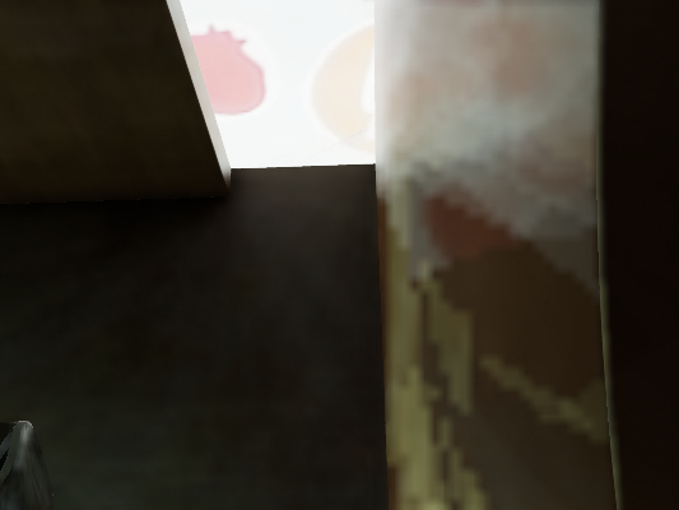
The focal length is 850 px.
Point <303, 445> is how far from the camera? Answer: 11.3 inches
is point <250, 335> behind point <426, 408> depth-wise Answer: Yep
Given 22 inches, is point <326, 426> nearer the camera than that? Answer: Yep
